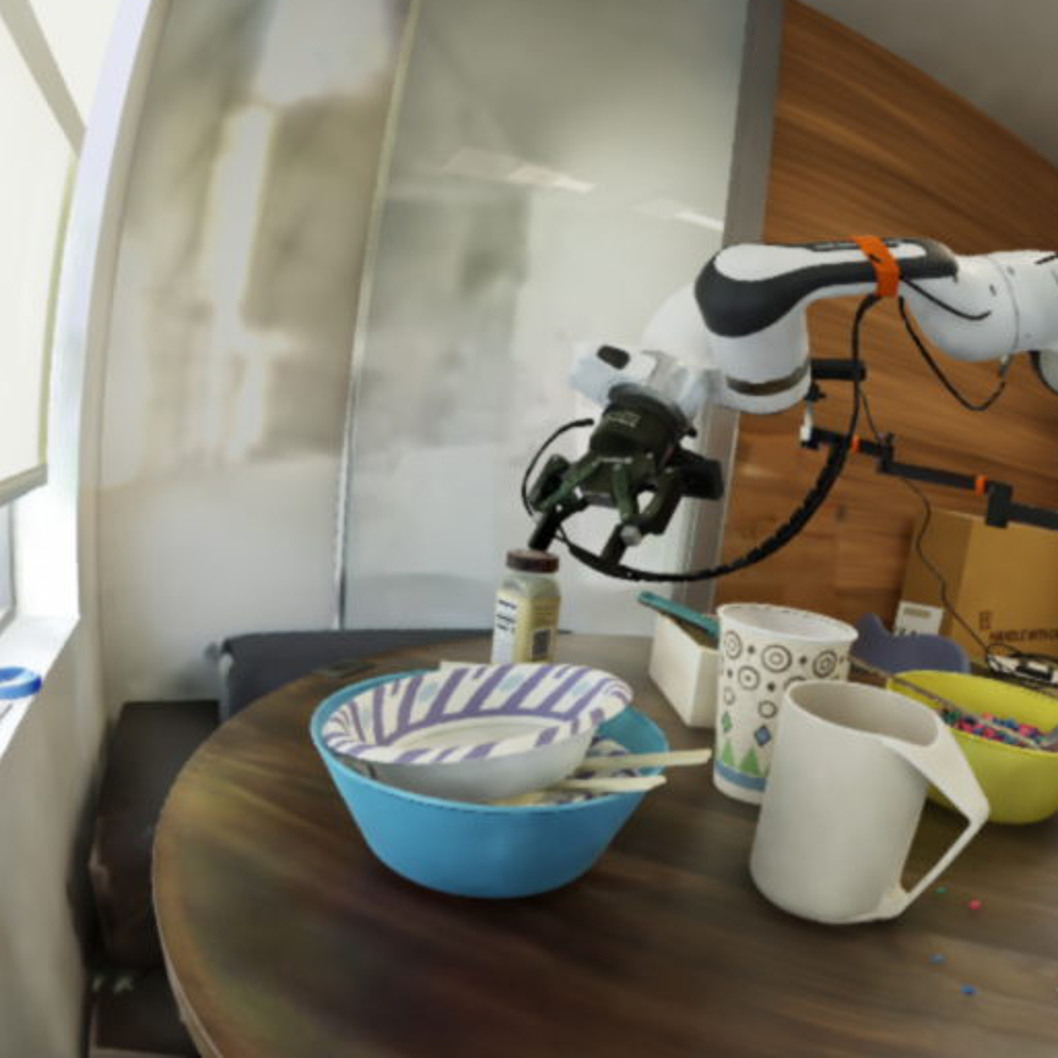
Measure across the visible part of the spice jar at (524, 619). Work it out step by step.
Real span ≈ 5.4 cm
Edge pixels: (495, 616), (558, 623)
Span in the image = √((558 − 495)² + (623 − 616)²) = 63 px
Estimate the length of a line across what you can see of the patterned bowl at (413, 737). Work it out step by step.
Real span ≈ 11.8 cm
Edge pixels: (335, 748), (606, 721)
Span in the image = √((606 − 335)² + (748 − 721)²) = 272 px
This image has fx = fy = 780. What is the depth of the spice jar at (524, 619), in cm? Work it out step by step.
Depth = focal length × real span ÷ span in the image = 780 × 5.4 ÷ 63 = 66.9 cm
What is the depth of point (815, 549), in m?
2.42
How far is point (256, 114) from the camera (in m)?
1.37
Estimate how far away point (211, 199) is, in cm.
139.6
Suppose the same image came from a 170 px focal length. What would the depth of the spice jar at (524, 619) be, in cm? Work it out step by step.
Depth = focal length × real span ÷ span in the image = 170 × 5.4 ÷ 63 = 14.6 cm
